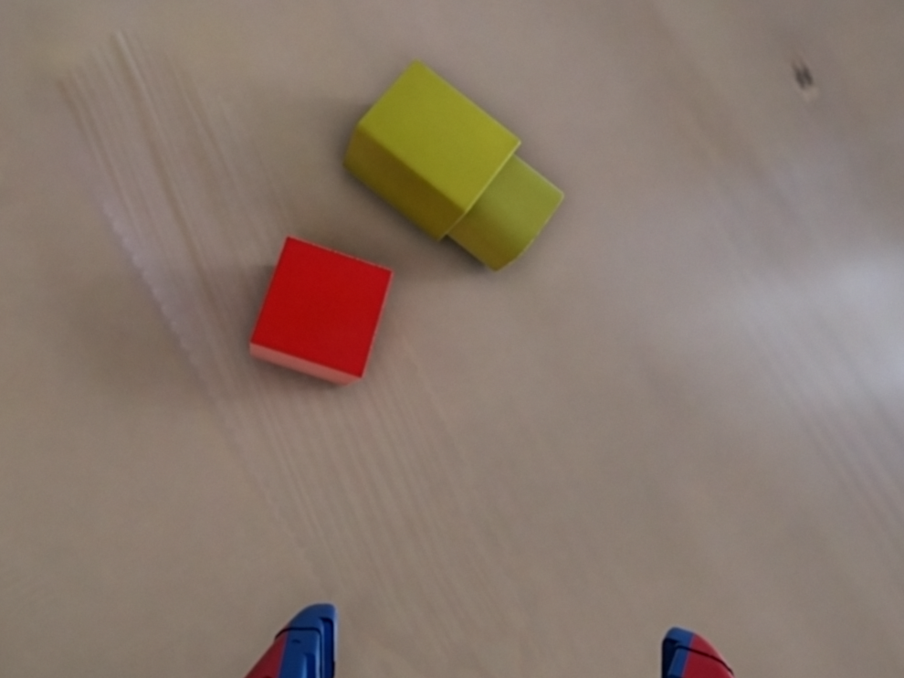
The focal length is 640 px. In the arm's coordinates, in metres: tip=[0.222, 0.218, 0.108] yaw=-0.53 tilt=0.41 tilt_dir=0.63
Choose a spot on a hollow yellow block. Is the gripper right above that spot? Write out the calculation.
Hollow yellow block: pixel (408, 139)
Going straight down, the gripper lands at: (357, 558)
Gap right in the picture: about 0.009 m
Gap up in the picture: about 0.117 m
Picture right, in the arm's axes = (cos(yaw), sin(yaw)) = (cos(-0.53), sin(-0.53)) = (0.863, -0.506)
Picture up, in the arm's axes = (-sin(yaw), cos(yaw)) = (0.506, 0.863)
Move = gap right * picture right + gap up * picture up = 0.009 * (0.863, -0.506) + 0.117 * (0.506, 0.863) = (0.067, 0.096) m
Target = tip + move = (0.222, 0.218) + (0.067, 0.096) = (0.289, 0.314) m
Length of the move = sqrt(0.067^2 + 0.096^2) = 0.117 m
Lined up (within 0.02 m)? 0.117 >= 0.02, so no
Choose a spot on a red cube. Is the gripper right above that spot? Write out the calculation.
Red cube: pixel (307, 312)
Going straight down, the gripper lands at: (357, 558)
Gap right in the picture: about -0.018 m
Gap up in the picture: about 0.065 m
Picture right, in the arm's axes = (cos(yaw), sin(yaw)) = (cos(-0.53), sin(-0.53)) = (0.863, -0.506)
Picture up, in the arm's axes = (-sin(yaw), cos(yaw)) = (0.506, 0.863)
Move = gap right * picture right + gap up * picture up = -0.018 * (0.863, -0.506) + 0.065 * (0.506, 0.863) = (0.017, 0.065) m
Target = tip + move = (0.222, 0.218) + (0.017, 0.065) = (0.239, 0.283) m
Length of the move = sqrt(0.017^2 + 0.065^2) = 0.067 m
Lined up (within 0.02 m)? 0.067 >= 0.02, so no
